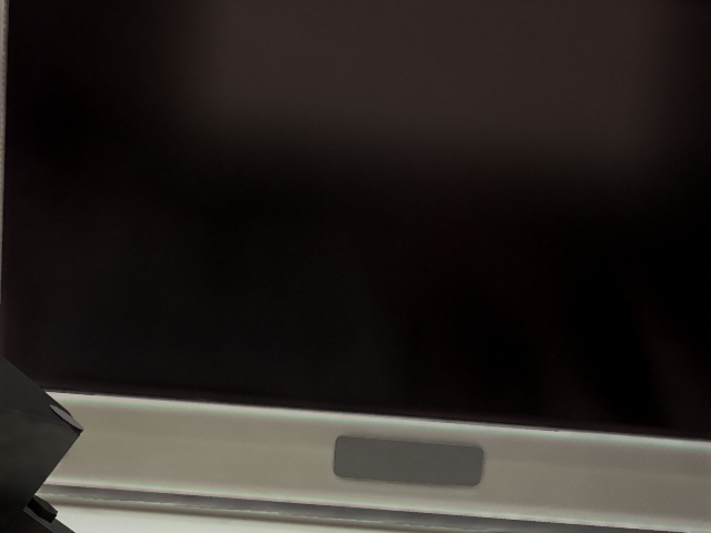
From where this photo was taken, how far away is the surface at x=46, y=381?
Close to 358 millimetres.
Say the depth of the surface at x=218, y=511.
Roughly 369 millimetres.
From where this photo was taken, how far away is the surface at x=109, y=317?
Roughly 353 millimetres.
How far back from the lens is the surface at x=393, y=302?
Approximately 354 millimetres.
